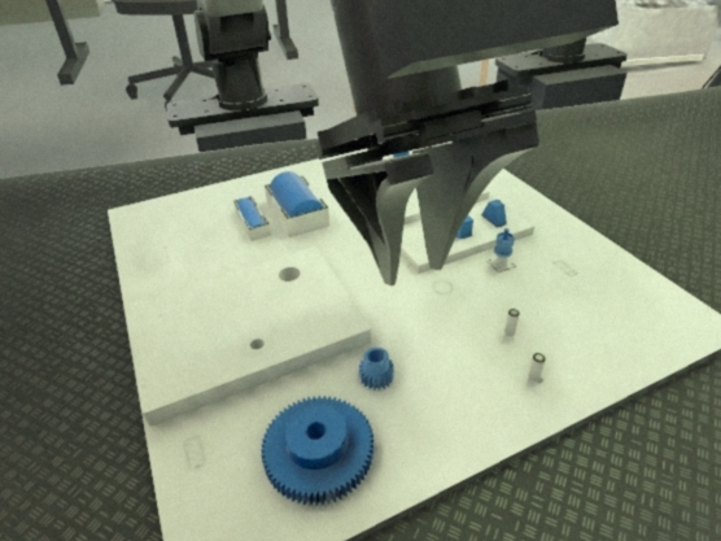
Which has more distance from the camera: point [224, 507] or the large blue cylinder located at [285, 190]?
large blue cylinder located at [285, 190]

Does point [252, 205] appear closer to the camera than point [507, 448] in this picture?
no

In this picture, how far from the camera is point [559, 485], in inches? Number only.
11.3

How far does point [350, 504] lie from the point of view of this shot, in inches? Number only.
10.9

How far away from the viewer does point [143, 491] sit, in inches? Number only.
11.6

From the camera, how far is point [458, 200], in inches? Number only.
11.5

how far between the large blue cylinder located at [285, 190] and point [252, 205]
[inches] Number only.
1.5

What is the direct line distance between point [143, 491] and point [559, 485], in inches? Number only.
9.0

